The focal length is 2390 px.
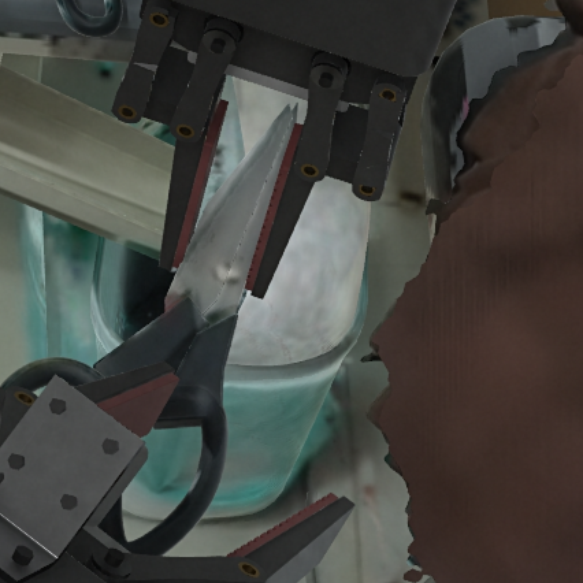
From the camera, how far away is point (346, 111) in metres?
0.787

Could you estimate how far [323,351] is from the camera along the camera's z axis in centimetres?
146.4

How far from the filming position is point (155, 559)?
593mm

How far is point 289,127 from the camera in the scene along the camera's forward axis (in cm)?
87.1

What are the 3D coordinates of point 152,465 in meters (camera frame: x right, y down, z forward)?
(-0.093, 0.117, 1.599)

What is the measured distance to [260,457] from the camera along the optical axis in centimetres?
160.1

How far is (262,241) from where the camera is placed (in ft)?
2.687

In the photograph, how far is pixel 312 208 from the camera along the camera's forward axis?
4.632 feet

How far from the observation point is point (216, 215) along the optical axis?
2.785ft

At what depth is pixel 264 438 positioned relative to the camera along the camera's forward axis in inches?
61.80

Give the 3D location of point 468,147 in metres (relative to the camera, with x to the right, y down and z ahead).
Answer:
(0.073, -0.060, 0.991)

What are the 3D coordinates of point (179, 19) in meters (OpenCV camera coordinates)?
(-0.034, -0.084, 0.744)
